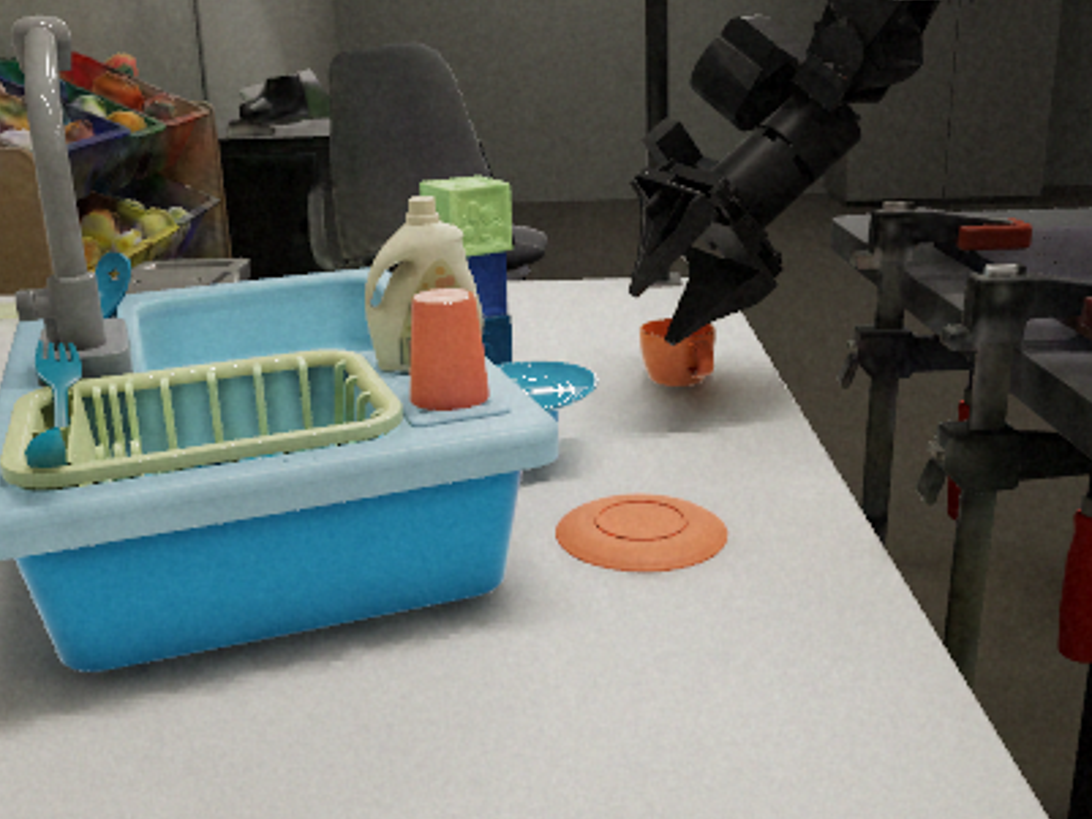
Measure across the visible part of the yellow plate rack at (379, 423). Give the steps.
True span ≈ 18.1 cm
Edges: (2, 445), (386, 386)
Span in pixels = √((386 − 2)² + (445 − 386)²) = 389 px
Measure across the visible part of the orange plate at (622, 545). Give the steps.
True span ≈ 9.6 cm
Edges: (555, 531), (727, 531)
Span in pixels = 727 − 555 = 172 px
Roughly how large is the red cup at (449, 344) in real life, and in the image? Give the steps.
True span ≈ 6.1 cm
Edges: (449, 288), (449, 410)
Span in pixels = 410 − 288 = 122 px
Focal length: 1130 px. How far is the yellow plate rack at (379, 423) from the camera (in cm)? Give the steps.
Depth = focal length × true span / span in pixels = 1130 × 18.1 / 389 = 52.6 cm
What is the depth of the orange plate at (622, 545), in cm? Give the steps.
Depth = focal length × true span / span in pixels = 1130 × 9.6 / 172 = 63.1 cm
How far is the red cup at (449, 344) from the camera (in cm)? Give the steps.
Depth = focal length × true span / span in pixels = 1130 × 6.1 / 122 = 56.5 cm
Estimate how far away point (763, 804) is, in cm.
42.4
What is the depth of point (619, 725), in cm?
47.4
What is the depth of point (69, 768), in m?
0.459
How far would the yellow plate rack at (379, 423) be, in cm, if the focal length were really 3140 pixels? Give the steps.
Depth = focal length × true span / span in pixels = 3140 × 18.1 / 389 = 146.1 cm
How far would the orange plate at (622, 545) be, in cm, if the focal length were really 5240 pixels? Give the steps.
Depth = focal length × true span / span in pixels = 5240 × 9.6 / 172 = 292.5 cm
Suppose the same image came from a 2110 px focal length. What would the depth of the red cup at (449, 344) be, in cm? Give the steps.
Depth = focal length × true span / span in pixels = 2110 × 6.1 / 122 = 105.5 cm
